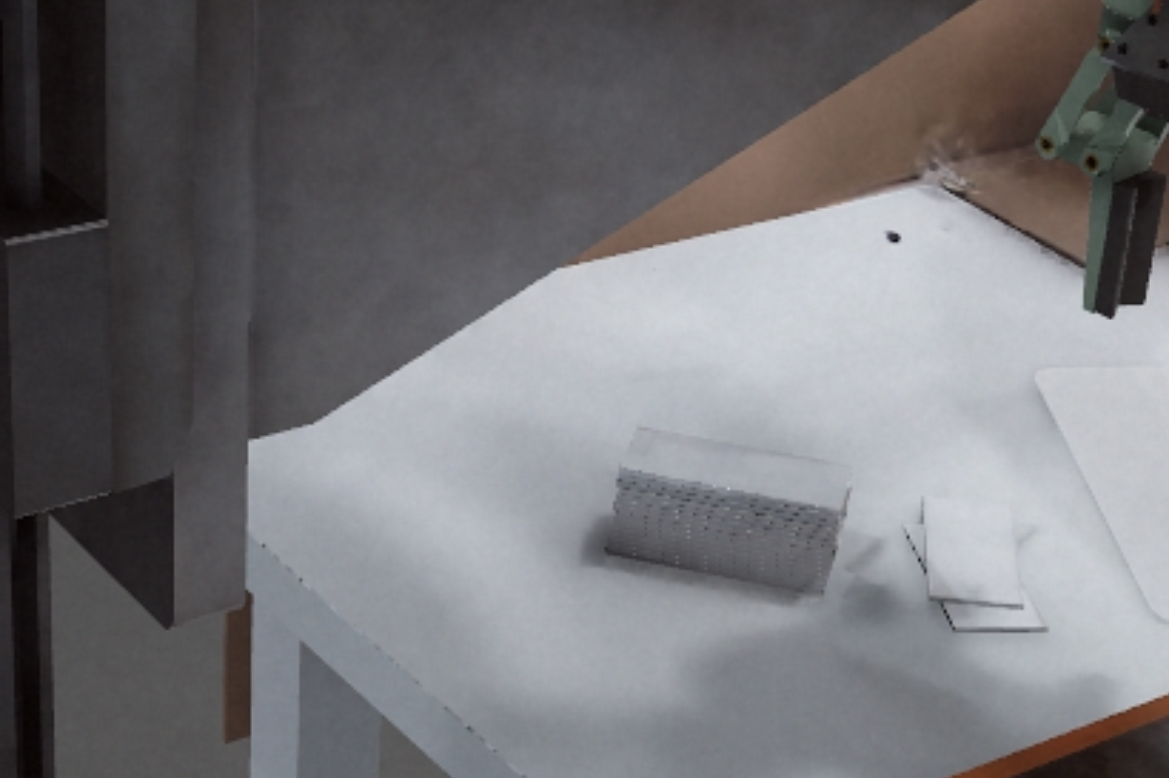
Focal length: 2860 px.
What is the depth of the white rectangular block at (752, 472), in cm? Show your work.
Real size ≈ 8.3 cm
Opposite edges: (627, 449), (846, 490)
Size in the image = √((846 - 627)² + (490 - 449)²) = 223 px
Depth = focal length × real size / size in the image = 2860 × 8.3 / 223 = 106.4 cm
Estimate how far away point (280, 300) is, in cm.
41.6
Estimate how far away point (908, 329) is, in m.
1.254
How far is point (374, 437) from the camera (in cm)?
112.5
